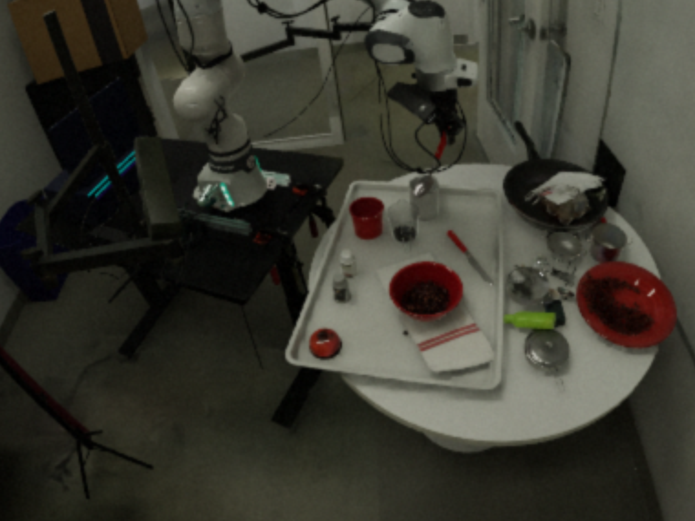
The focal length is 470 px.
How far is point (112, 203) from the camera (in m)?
1.38
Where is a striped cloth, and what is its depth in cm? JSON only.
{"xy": [458, 346], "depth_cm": 93.5}
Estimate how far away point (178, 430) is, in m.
1.63
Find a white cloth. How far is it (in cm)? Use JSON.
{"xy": [571, 191], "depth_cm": 113.5}
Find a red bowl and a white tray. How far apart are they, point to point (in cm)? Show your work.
Red bowl: pixel (438, 275), depth ≈ 106.3 cm
White tray: pixel (370, 344), depth ≈ 98.9 cm
Gap in the image plane ≈ 21.5 cm
Depth gap = 106.3 − 98.9 = 7.4 cm
Total distance = √(gap in the image plane² + depth gap²) = √(21.5² + 7.4²) = 22.7 cm
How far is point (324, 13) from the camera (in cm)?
246.0
